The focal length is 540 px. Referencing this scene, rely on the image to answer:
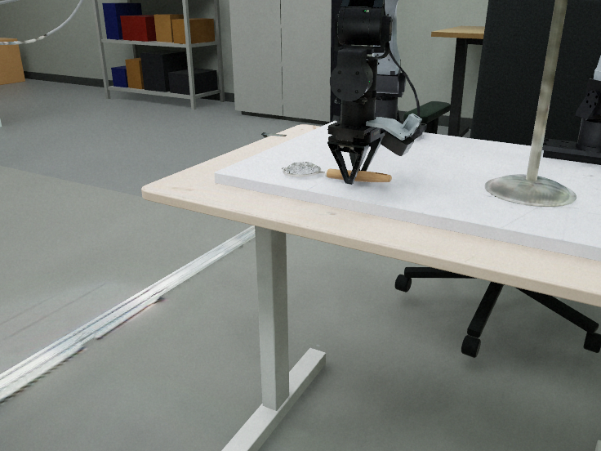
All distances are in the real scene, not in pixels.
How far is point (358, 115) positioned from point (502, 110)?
102.8cm

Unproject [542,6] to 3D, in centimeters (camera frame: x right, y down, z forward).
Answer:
(71.9, -64.9, 152.4)

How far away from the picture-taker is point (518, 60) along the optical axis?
161.3 cm

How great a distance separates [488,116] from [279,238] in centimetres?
98.2

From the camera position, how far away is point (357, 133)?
2.760ft

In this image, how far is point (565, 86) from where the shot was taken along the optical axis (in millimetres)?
1567

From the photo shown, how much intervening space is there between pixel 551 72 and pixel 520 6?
90.4 centimetres

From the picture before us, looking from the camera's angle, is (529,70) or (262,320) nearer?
(262,320)

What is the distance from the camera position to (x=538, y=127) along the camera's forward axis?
0.84m

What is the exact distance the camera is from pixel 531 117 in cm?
165.3

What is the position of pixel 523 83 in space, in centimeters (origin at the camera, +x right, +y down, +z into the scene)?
(70.3, -44.6, 163.0)

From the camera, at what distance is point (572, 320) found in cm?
147.2

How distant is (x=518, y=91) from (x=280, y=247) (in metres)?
1.01

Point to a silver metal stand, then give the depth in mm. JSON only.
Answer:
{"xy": [552, 193], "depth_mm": 847}

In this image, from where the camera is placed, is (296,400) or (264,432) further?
(296,400)

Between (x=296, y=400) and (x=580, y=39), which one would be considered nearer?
(x=296, y=400)

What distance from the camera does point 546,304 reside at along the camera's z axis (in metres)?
1.52

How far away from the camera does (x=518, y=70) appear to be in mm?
1625
